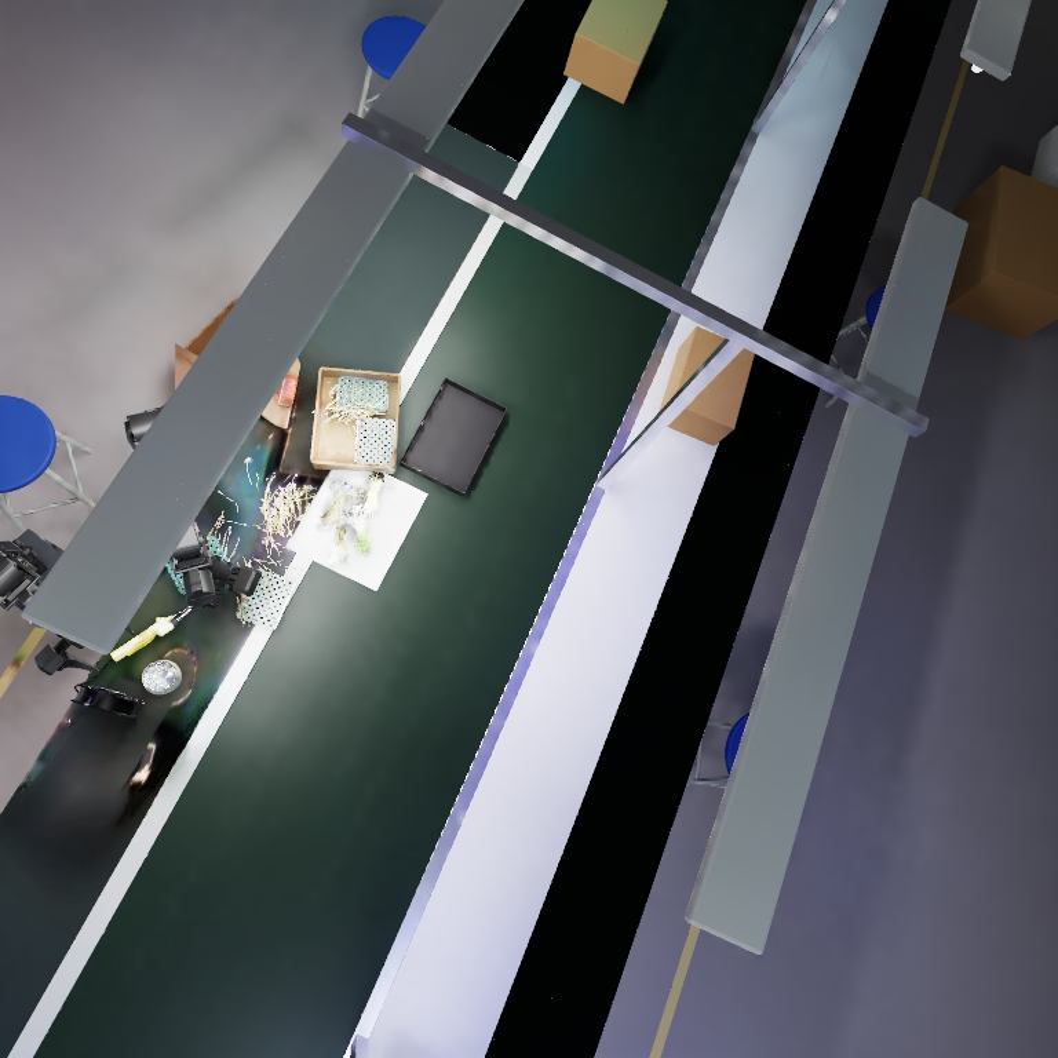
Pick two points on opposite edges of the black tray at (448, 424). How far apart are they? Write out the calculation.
Physical size ≈ 19.4 cm
Edge pixels: (421, 420), (486, 453)
Size in pixels = sqrt((486 - 421)^2 + (453 - 420)^2) = 73 px
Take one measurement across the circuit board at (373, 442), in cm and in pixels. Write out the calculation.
Physical size ≈ 12.6 cm
Edge pixels: (372, 464), (375, 418)
Size in pixels = sqrt((375 - 372)^2 + (464 - 418)^2) = 46 px
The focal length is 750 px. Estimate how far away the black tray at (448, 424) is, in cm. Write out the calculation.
Depth = focal length * physical size / size in pixels = 750 * 19.4 / 73 = 199.3 cm
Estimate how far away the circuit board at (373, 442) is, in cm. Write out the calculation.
Depth = focal length * physical size / size in pixels = 750 * 12.6 / 46 = 205.4 cm
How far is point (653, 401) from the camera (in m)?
2.21
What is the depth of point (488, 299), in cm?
217.9
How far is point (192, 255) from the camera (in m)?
2.73
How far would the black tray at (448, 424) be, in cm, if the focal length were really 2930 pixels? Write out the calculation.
Depth = focal length * physical size / size in pixels = 2930 * 19.4 / 73 = 778.7 cm
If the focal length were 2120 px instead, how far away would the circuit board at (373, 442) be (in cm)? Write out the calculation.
Depth = focal length * physical size / size in pixels = 2120 * 12.6 / 46 = 580.7 cm
